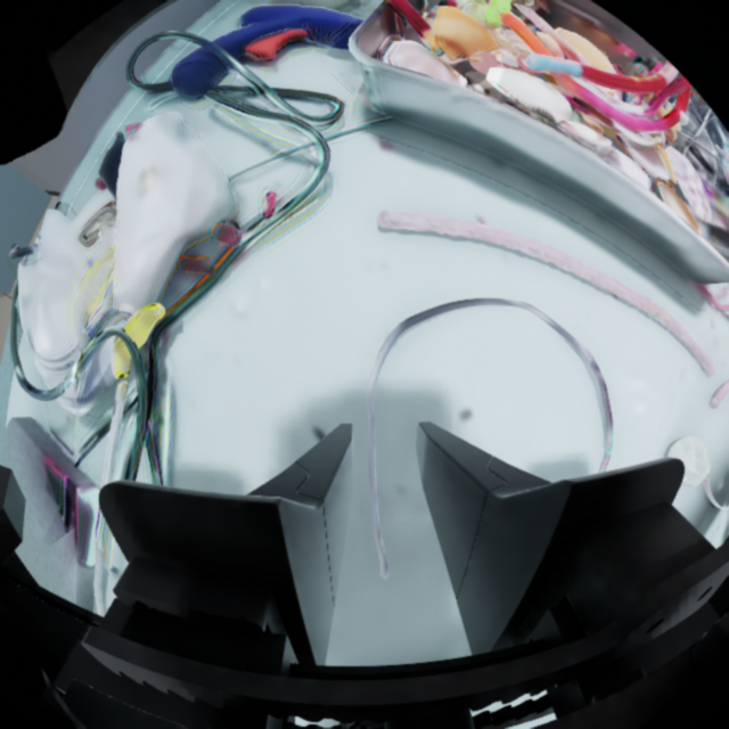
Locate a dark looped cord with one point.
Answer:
[140,375]

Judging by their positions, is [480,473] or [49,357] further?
[49,357]

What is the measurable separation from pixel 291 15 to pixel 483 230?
0.641 ft

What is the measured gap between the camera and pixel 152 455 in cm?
12.4

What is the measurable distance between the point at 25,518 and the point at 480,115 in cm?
31.0

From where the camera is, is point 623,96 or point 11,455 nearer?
point 11,455

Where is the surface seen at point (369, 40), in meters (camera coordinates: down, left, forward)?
(-0.163, -0.003, 0.114)

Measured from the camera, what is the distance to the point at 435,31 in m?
0.115

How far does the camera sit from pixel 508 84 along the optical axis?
0.389ft

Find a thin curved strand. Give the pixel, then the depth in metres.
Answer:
[403,327], 0.131 metres

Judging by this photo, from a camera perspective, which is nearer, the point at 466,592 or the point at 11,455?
the point at 466,592

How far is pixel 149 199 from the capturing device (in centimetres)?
10.3

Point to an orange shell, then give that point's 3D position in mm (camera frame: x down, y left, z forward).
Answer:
[445,19], at (-189, -45, 112)

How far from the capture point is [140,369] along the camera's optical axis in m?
0.112

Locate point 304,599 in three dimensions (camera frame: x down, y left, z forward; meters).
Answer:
(0.037, 0.009, 0.043)

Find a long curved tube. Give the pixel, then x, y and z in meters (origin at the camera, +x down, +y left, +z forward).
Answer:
(559, 68), at (-0.162, -0.107, 0.112)

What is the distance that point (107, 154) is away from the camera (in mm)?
124

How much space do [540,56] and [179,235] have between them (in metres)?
0.206

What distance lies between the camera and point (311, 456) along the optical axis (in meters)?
0.078

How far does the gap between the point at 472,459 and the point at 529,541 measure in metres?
0.031

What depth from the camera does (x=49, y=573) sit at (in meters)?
0.103
